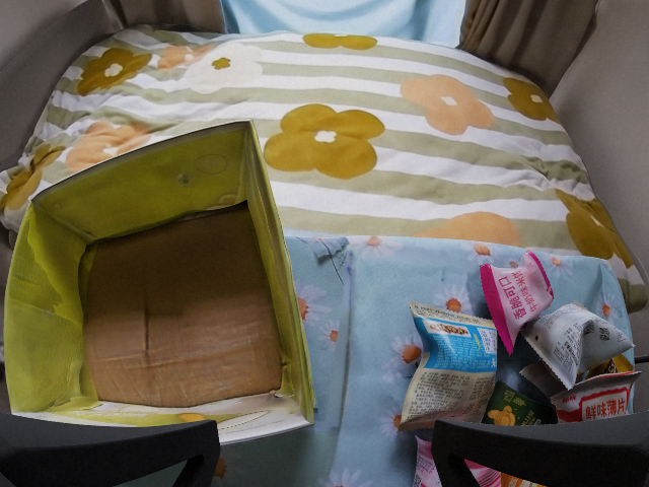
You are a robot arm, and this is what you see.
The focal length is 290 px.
1. Tell me which of the yellow-green box near (124, 280) and the pale snack bag near (574, 333) sits nearer to the lens.
The pale snack bag.
2. How far back from the lens is pixel (500, 175)?
Approximately 0.630 m.
3. Depth to pixel (454, 444), please.
Approximately 0.063 m.
4. How much farther than pixel (186, 322) is pixel (106, 38) from the camera?
Approximately 0.498 m.
5. Of pixel (189, 143) and pixel (495, 280), is the latter farther from the camera?
Yes.
6. distance the yellow-green box near (124, 280) and the pale snack bag near (574, 333)
Approximately 0.514 m.
7. For this image, determine the depth of pixel (128, 337).
Approximately 0.270 m.
